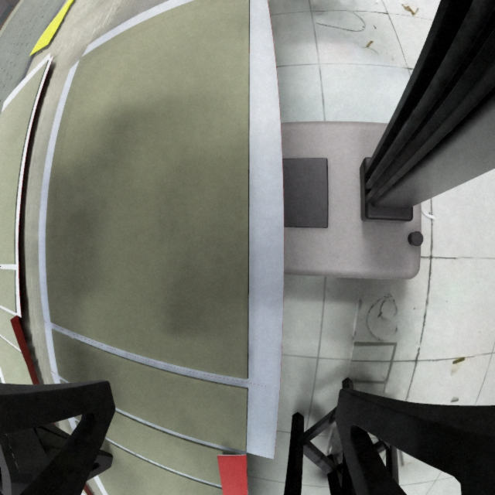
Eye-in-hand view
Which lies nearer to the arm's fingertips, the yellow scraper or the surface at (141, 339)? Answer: the surface at (141, 339)
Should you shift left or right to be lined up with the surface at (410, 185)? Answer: right
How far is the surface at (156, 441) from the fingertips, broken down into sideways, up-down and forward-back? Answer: 4.7 centimetres to the left, 6.6 centimetres down, 4.3 centimetres forward
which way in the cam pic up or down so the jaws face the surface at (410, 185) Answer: up
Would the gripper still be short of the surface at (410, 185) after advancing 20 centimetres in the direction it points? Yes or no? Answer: yes
